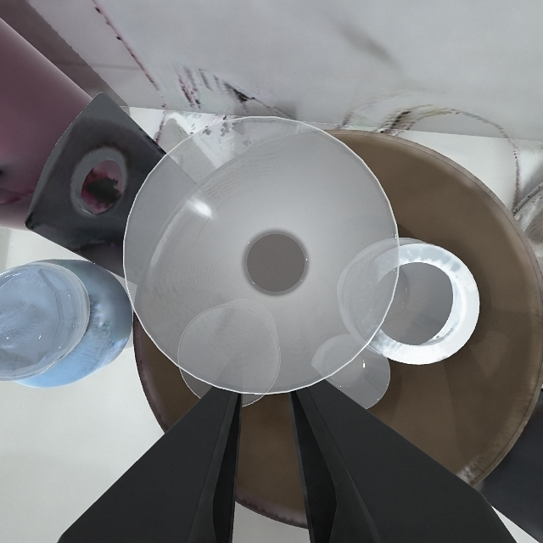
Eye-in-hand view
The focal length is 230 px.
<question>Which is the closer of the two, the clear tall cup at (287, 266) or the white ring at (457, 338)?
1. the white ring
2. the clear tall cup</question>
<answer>1. the white ring</answer>
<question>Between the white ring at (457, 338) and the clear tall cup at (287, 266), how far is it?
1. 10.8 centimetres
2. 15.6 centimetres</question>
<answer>1. 10.8 centimetres</answer>
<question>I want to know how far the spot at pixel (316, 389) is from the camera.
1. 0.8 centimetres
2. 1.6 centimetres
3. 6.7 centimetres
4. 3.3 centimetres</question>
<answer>3. 6.7 centimetres</answer>
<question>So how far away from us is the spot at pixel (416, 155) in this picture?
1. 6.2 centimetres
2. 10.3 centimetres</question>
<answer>2. 10.3 centimetres</answer>
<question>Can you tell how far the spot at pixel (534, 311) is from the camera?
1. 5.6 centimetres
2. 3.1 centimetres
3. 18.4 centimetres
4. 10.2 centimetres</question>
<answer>4. 10.2 centimetres</answer>
